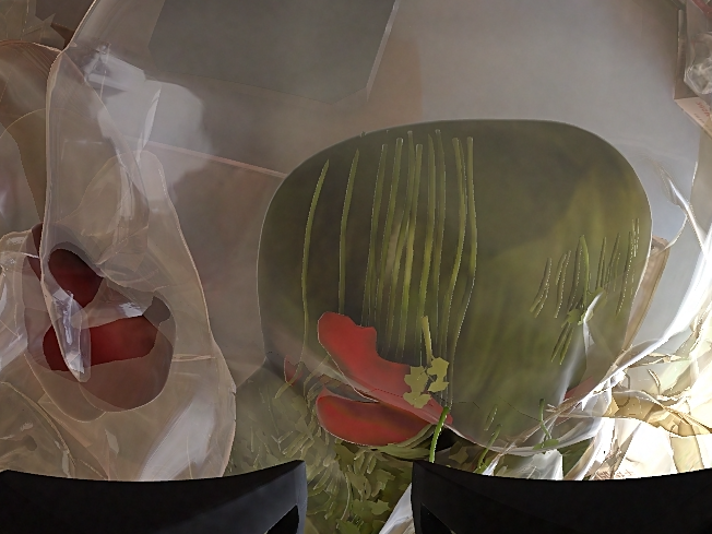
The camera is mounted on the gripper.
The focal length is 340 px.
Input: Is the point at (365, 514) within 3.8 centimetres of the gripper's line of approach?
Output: no
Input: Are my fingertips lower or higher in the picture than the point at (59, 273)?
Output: lower
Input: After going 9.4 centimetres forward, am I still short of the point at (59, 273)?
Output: no
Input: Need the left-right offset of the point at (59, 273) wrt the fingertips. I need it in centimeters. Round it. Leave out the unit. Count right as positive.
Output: -15
